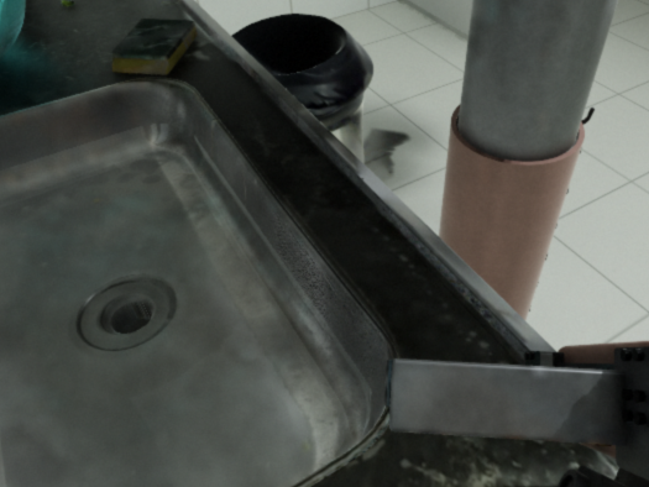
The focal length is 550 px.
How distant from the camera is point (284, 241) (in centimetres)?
52.7

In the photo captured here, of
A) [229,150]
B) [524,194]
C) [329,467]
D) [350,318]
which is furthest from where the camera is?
[524,194]

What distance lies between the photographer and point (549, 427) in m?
0.165

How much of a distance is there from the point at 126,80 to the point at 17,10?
0.162 meters

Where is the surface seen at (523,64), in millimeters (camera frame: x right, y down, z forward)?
(219, -195, 594)

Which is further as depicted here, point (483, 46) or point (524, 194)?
point (524, 194)

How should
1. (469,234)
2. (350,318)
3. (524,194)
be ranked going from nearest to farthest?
(350,318)
(524,194)
(469,234)

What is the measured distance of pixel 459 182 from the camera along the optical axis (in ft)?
2.456

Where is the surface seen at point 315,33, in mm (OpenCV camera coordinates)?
(-16, -575, 1552)

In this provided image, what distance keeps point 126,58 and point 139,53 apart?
1.8 centimetres

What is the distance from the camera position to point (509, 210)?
723 millimetres

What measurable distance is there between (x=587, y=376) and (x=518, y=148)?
0.547 metres

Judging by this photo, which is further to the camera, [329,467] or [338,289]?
[338,289]

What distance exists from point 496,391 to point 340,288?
278 millimetres

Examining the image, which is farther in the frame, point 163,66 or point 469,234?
point 469,234

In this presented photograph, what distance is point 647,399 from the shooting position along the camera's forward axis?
0.493 ft

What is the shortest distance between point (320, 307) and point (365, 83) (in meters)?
1.076

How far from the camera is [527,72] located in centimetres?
59.8

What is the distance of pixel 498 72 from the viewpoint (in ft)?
2.022

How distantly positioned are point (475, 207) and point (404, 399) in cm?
60.9

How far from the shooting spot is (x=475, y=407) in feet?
0.557

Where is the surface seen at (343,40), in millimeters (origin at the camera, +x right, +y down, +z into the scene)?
(54, -518, 1434)

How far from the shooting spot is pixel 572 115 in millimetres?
643
